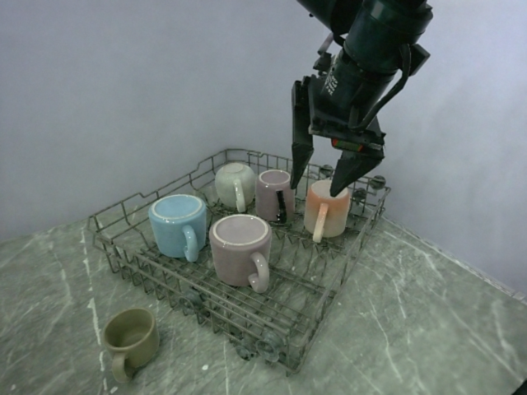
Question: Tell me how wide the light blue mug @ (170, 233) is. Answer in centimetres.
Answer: 9.4

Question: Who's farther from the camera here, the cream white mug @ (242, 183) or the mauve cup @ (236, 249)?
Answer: cream white mug

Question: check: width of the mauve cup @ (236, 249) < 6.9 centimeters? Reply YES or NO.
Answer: NO

